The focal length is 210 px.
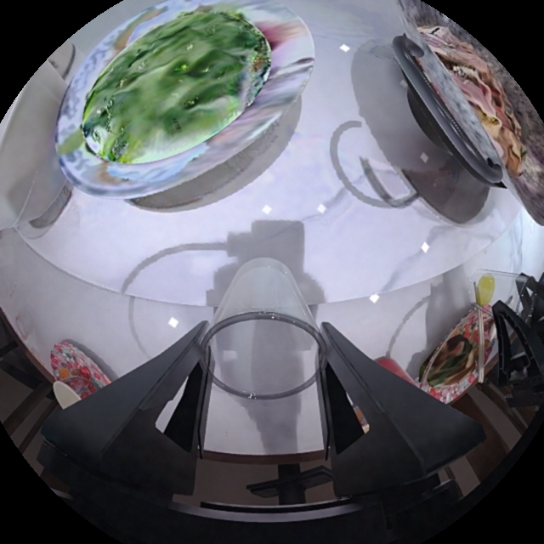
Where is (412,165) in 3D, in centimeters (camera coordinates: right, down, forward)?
(14.5, -11.0, 16.8)

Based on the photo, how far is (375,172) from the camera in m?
0.170

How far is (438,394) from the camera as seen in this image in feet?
0.874

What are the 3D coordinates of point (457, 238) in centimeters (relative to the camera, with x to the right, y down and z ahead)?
(22.2, -4.0, 18.5)

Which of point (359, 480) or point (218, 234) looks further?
point (218, 234)

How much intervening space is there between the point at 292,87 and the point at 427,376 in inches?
15.44

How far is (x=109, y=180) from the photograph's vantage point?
109mm

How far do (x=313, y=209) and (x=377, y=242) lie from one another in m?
0.070

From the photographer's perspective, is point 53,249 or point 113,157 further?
point 53,249

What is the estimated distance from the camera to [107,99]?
0.092 m

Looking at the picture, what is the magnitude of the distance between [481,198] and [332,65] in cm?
24.8

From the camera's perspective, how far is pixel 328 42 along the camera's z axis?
0.438 ft

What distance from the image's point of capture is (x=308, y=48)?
0.085 metres

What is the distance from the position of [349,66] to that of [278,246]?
0.710 feet

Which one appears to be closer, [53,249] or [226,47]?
[226,47]

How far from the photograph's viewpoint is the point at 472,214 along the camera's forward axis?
17.8 centimetres

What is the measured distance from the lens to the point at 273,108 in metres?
0.101
